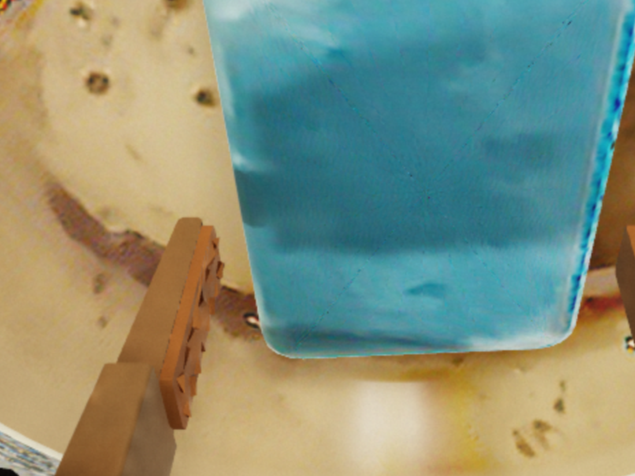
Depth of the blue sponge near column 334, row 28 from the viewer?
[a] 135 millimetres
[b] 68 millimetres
[a] 135 millimetres
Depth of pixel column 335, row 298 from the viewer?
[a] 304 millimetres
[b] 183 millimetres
[b] 183 millimetres
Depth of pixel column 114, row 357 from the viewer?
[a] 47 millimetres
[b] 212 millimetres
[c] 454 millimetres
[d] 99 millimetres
[b] 212 millimetres
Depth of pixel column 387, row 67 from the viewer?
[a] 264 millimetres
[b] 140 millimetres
[b] 140 millimetres
